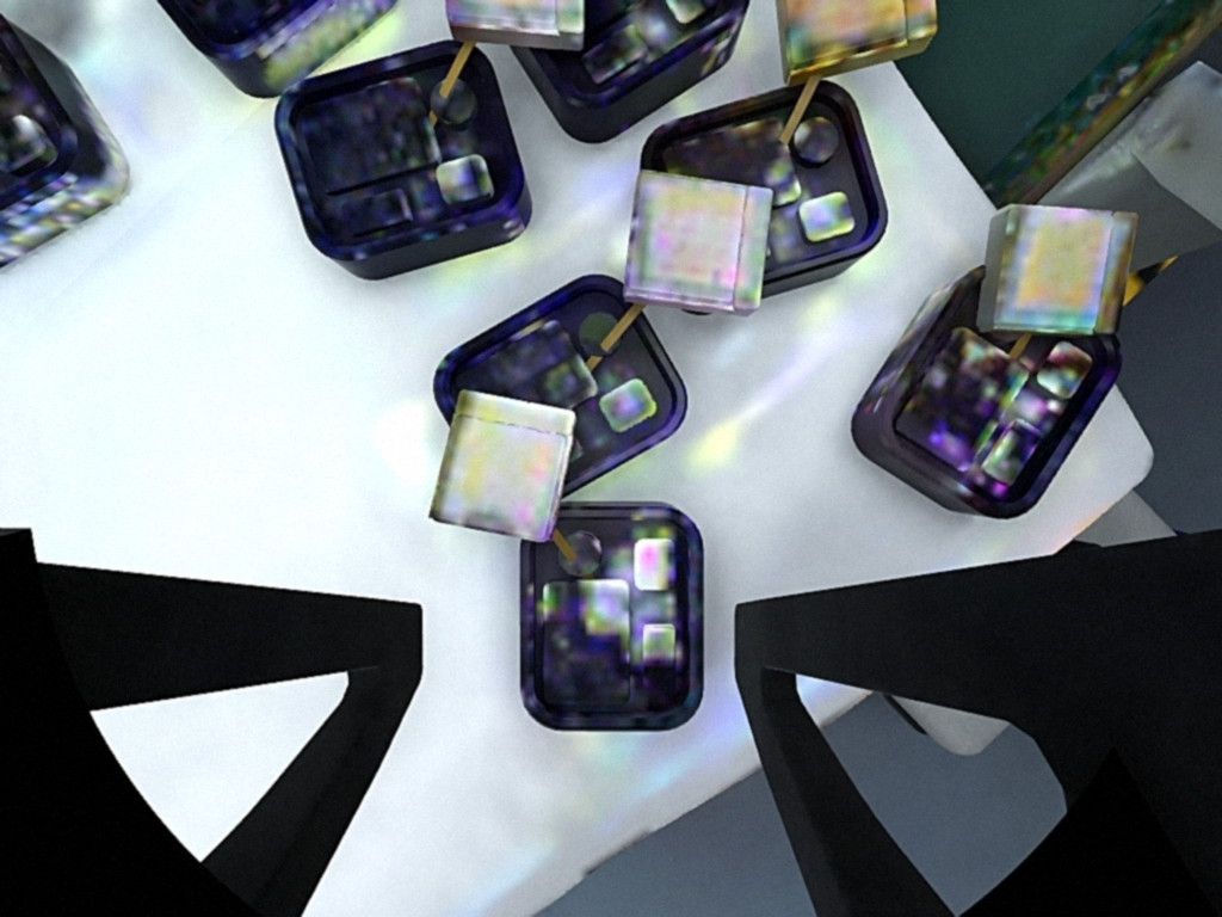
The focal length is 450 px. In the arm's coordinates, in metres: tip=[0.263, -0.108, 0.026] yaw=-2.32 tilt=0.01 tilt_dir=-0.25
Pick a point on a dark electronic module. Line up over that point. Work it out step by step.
Dark electronic module: pixel (627, 670)
Spot straight below the gripper: (582, 618)
Gap right in the picture ≈ 0.010 m
Gap up in the picture ≈ -0.011 m
Picture right, in the arm's axes = (cos(yaw), sin(yaw)) = (cos(-2.32), sin(-2.32)) = (-0.681, -0.732)
Picture up, in the arm's axes = (-sin(yaw), cos(yaw)) = (0.732, -0.681)
Move = gap right × picture right + gap up × picture up = 0.010 × (-0.681, -0.732) + (-0.011) × (0.732, -0.681) = (-0.015, 0.000) m
New position = tip + move = (0.263, -0.108) + (-0.015, 0.000) = (0.248, -0.108) m
Length of the move = √((-0.015)² + 0.000²) = 0.015 m
Lined up to begin with (within 0.02 m)? 0.015 < 0.02, so yes
